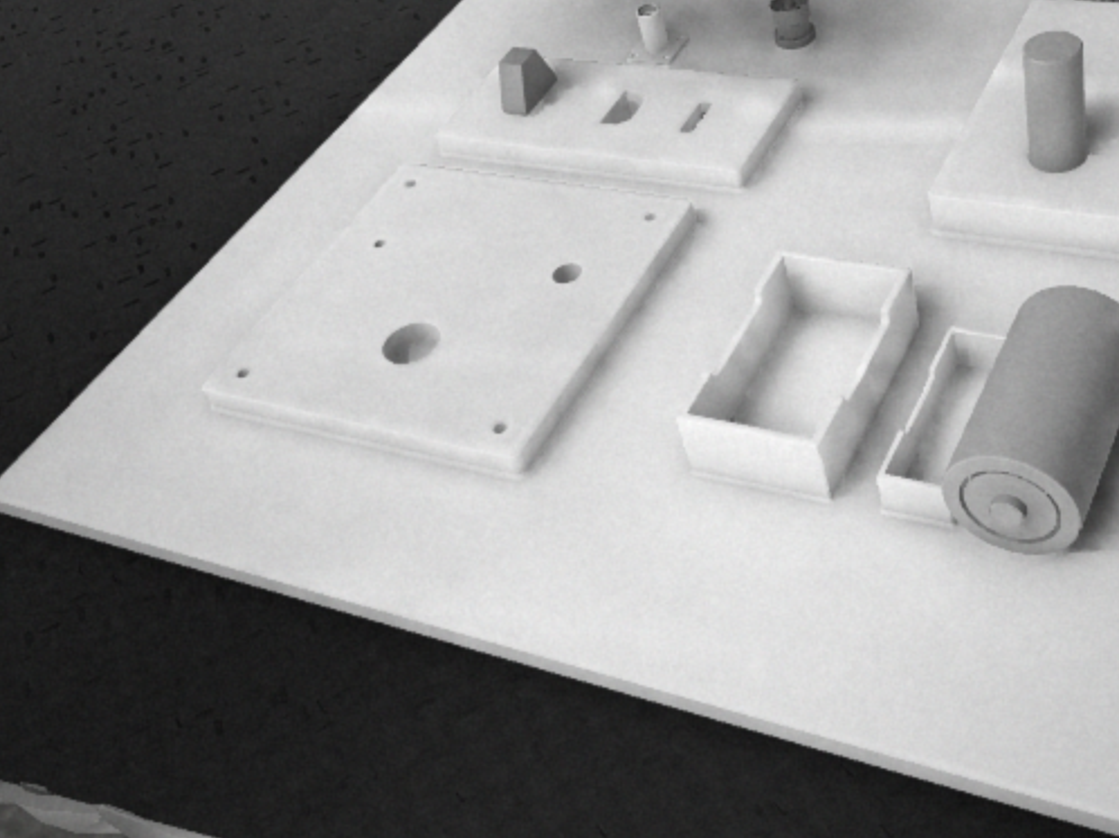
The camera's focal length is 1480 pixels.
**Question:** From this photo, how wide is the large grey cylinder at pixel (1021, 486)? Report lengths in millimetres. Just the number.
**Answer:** 32

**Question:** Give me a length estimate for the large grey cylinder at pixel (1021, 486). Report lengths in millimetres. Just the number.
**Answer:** 65

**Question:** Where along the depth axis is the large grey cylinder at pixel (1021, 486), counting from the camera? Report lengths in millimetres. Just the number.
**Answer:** 325

